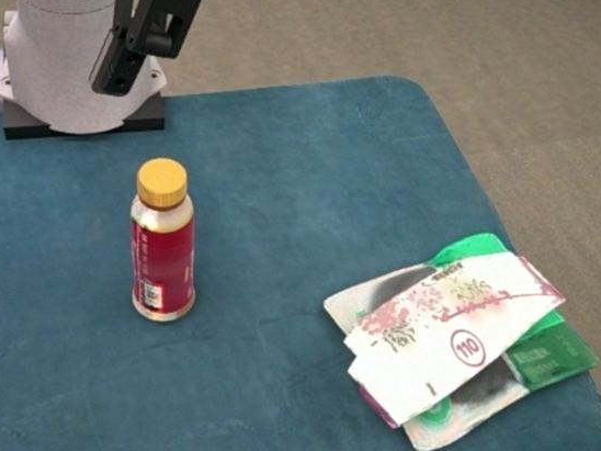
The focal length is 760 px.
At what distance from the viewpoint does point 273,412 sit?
2.141 feet

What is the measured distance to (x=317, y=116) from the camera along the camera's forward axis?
0.905 metres

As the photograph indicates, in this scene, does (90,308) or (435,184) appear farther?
(435,184)

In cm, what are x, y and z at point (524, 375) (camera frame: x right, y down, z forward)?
(20.4, 13.7, 69.2)

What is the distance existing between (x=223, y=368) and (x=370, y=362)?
134 mm

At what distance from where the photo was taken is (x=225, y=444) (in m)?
0.628

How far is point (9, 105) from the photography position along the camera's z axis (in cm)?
82.4

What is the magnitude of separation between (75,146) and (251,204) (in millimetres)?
205

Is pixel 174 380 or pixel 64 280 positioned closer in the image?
pixel 174 380

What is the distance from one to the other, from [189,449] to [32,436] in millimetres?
127

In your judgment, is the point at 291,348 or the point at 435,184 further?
the point at 435,184

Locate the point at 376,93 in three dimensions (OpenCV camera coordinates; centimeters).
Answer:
(9.4, -16.3, 94.7)

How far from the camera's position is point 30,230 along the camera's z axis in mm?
743

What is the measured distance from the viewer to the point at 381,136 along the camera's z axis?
89.7 centimetres

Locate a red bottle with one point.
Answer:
(155, 234)

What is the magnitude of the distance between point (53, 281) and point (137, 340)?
0.340 feet

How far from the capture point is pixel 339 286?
29.45 inches

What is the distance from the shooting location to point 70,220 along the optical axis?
29.85 inches
